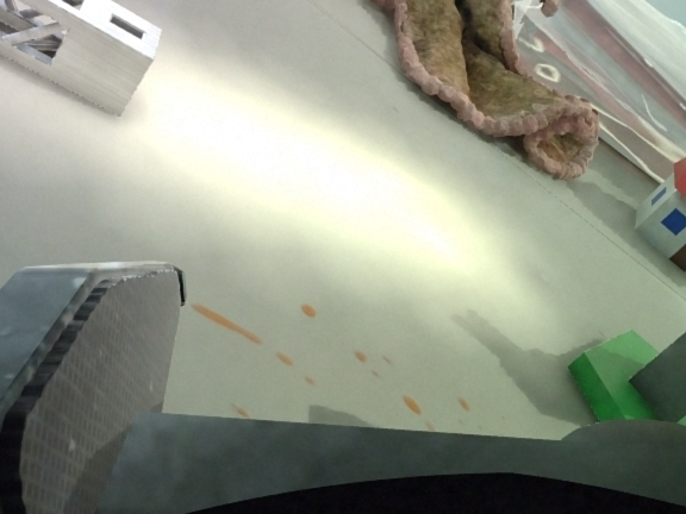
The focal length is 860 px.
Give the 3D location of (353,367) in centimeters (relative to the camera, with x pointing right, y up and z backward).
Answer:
(0.3, -3.1, -24.1)

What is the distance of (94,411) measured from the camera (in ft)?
0.22

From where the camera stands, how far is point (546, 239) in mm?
405

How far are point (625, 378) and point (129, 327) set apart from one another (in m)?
0.27

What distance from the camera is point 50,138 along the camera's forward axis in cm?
23.2

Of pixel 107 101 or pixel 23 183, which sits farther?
pixel 107 101

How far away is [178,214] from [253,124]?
7.7cm

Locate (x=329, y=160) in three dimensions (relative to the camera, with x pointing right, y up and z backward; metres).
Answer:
(-0.005, 0.037, -0.326)

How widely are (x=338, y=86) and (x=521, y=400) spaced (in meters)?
0.17

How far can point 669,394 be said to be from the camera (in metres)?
0.31

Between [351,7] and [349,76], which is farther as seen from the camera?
[351,7]

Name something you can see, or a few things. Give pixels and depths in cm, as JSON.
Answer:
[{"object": "house", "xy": [673, 210], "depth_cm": 49.2}, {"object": "brown cloth", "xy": [490, 73], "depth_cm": 48.5}]

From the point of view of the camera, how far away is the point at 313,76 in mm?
376

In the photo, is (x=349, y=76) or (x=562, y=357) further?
(x=349, y=76)

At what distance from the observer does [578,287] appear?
386 mm

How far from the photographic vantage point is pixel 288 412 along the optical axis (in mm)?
211

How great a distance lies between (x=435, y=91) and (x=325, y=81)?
0.273 feet

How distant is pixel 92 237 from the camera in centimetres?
21.4
